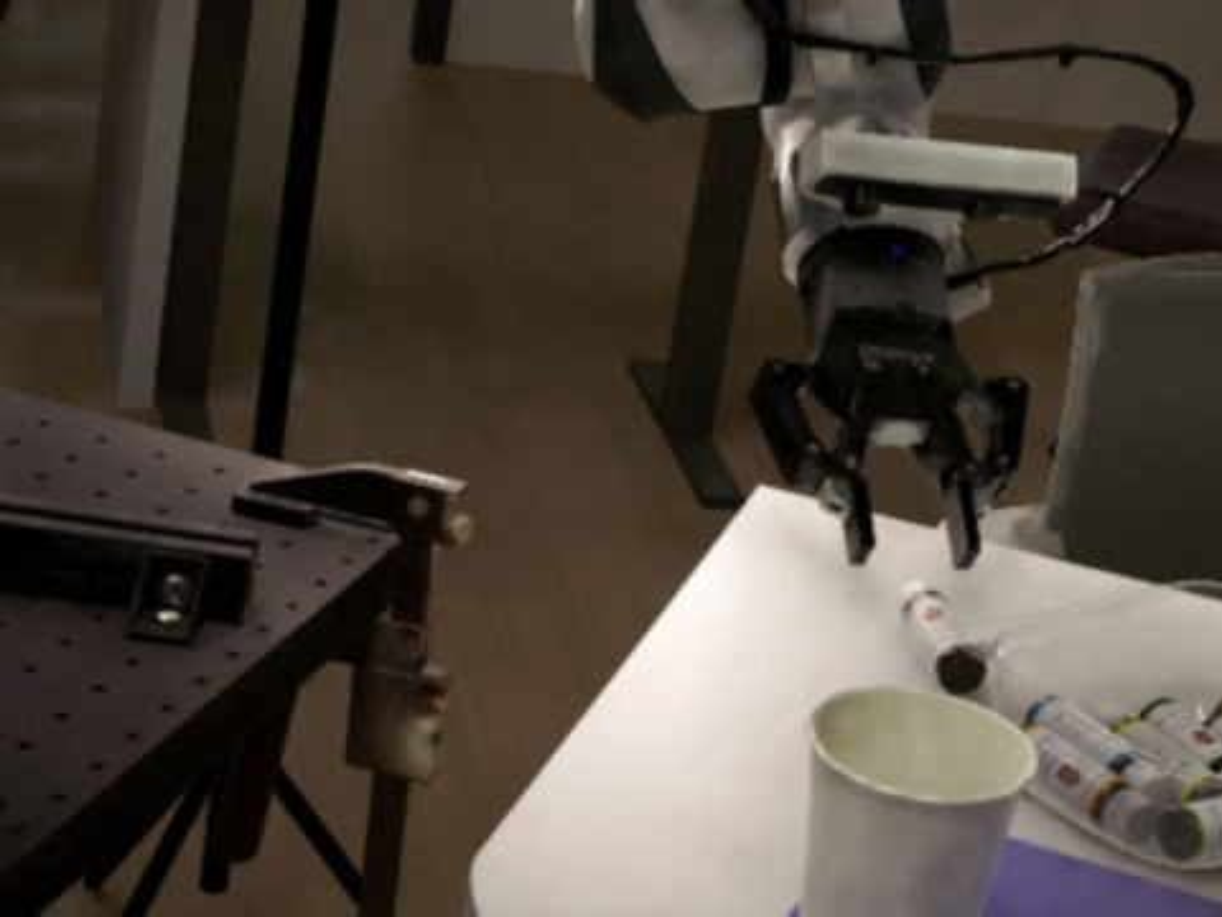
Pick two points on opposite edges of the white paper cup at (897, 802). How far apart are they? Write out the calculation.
Real size ≈ 7.7 cm
Edge pixels: (807, 799), (1017, 806)
Size in the image = √((1017 - 807)² + (806 - 799)²) = 210 px
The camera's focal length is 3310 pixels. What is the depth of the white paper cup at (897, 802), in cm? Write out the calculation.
Distance = focal length × real size / size in the image = 3310 × 7.7 / 210 = 121.4 cm
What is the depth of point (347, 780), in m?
2.92
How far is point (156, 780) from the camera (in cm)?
128.6
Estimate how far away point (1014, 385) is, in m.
1.64
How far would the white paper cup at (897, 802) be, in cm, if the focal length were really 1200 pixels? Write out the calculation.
Distance = focal length × real size / size in the image = 1200 × 7.7 / 210 = 44.0 cm
